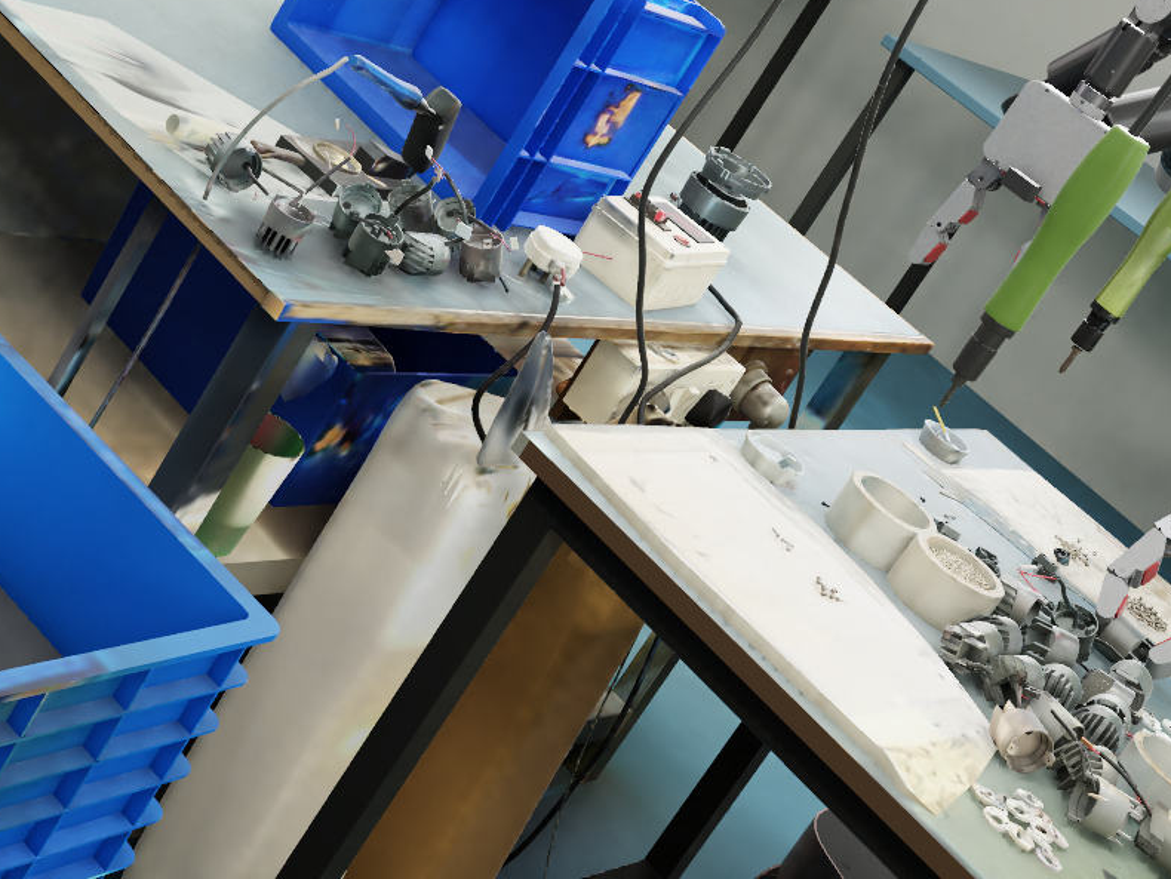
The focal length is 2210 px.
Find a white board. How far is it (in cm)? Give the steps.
Position in the image: (829, 618)
Endpoints: (618, 425), (979, 774)
Size in pixels = sqrt((979 - 618)^2 + (774 - 425)^2) = 502 px
Real size: about 44.6 cm
Distance from the camera = focal length * real size / size in pixels = 2210 * 44.6 / 502 = 196.3 cm
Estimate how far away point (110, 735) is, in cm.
170.8
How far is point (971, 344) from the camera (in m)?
1.87
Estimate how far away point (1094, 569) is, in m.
2.48
